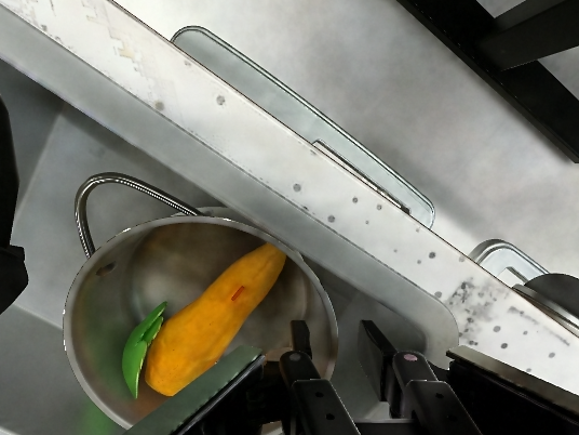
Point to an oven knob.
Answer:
(576, 308)

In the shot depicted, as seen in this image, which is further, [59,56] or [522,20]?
[522,20]

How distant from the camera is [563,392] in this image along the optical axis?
0.302 ft

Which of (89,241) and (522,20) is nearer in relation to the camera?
(89,241)

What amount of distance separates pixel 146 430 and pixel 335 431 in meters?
0.045

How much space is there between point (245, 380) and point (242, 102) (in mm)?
97

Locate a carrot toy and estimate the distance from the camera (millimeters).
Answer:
(201,324), 167 millimeters

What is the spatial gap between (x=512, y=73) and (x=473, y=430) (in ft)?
2.439

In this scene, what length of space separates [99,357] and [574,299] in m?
0.276

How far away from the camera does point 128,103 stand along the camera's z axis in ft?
0.378

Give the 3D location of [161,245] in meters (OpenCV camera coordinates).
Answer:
(-0.080, 0.018, 0.194)

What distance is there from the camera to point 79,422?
162 millimetres

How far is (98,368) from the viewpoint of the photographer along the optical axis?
15.5 cm

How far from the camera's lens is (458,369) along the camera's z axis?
11.1 cm

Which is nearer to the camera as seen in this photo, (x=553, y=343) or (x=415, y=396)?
(x=415, y=396)

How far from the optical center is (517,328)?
0.147 metres

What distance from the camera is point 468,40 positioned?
2.067ft

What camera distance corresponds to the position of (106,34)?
0.372ft

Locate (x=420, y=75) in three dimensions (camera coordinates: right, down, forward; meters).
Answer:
(0.250, -0.268, 0.671)
